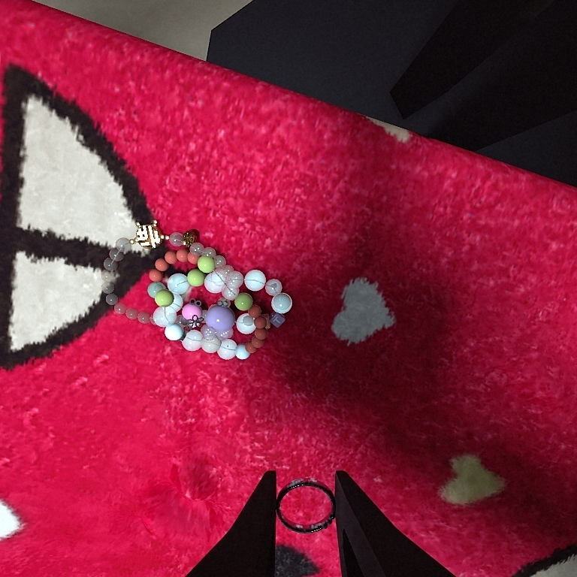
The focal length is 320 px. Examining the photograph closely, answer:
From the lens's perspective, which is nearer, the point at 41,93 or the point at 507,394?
the point at 41,93

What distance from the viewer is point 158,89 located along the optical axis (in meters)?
0.134

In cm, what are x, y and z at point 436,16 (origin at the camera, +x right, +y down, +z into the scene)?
(23.7, -43.3, 50.9)

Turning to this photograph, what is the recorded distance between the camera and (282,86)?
1.733ft

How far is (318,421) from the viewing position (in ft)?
0.536

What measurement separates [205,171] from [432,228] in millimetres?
104

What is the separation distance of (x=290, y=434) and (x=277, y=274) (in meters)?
0.083

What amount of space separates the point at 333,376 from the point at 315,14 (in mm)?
595

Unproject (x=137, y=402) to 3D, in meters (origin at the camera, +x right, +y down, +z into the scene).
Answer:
(-0.075, 0.057, 0.160)

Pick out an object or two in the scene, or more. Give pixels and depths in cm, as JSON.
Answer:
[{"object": "bead bracelet", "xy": [148, 232], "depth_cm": 14.3}, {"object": "colourful bead necklace", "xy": [179, 282], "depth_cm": 14.2}, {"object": "small dark ring", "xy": [285, 521], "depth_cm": 9.9}]

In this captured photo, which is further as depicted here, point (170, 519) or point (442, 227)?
point (170, 519)

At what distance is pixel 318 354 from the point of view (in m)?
0.156

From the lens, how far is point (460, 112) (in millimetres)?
536

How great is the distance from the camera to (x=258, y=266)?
0.488 ft

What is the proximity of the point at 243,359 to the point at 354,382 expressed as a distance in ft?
0.183

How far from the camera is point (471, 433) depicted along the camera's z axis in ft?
0.538

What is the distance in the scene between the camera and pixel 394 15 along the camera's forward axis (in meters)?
0.509

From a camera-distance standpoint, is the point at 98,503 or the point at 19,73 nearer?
the point at 19,73
